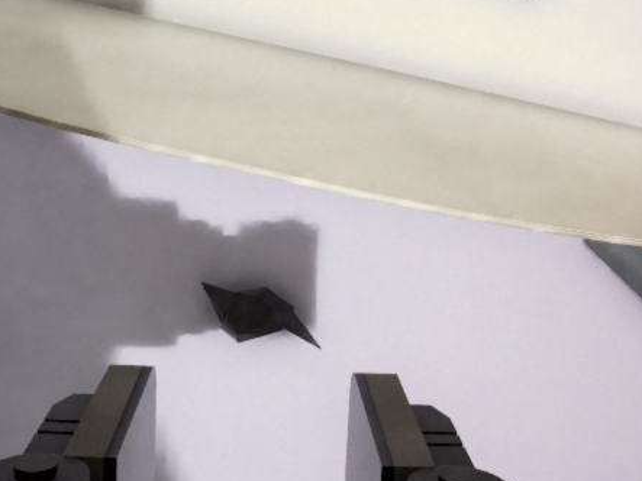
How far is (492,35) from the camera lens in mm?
233

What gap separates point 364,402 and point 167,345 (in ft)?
0.363

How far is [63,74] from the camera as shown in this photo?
0.582ft

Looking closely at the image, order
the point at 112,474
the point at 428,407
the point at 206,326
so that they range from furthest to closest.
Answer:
the point at 206,326 → the point at 428,407 → the point at 112,474

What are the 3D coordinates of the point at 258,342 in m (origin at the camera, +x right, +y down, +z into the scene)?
(-0.015, 0.025, 0.248)

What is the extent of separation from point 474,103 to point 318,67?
0.115 feet

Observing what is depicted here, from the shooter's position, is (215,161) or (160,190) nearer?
(215,161)

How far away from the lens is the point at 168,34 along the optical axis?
218mm

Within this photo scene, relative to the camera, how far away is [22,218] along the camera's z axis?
238mm

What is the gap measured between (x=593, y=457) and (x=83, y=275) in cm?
13.4

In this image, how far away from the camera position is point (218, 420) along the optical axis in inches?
9.90

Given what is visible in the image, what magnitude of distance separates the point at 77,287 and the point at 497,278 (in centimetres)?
10.0

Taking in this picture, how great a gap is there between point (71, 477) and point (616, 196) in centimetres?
11.2

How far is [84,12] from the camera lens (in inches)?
8.61

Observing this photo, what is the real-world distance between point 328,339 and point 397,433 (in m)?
0.115

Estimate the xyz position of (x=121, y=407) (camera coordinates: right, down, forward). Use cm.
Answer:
(-2.7, 2.3, 13.8)

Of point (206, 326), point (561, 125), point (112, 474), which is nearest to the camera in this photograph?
point (112, 474)

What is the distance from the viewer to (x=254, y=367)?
24.9 cm

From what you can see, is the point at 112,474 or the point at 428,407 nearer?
the point at 112,474

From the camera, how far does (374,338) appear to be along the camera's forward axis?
0.249 meters

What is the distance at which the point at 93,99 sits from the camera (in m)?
0.170

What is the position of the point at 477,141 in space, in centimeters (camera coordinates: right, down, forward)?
(3.0, -1.9, 19.9)

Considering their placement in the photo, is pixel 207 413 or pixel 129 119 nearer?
pixel 129 119
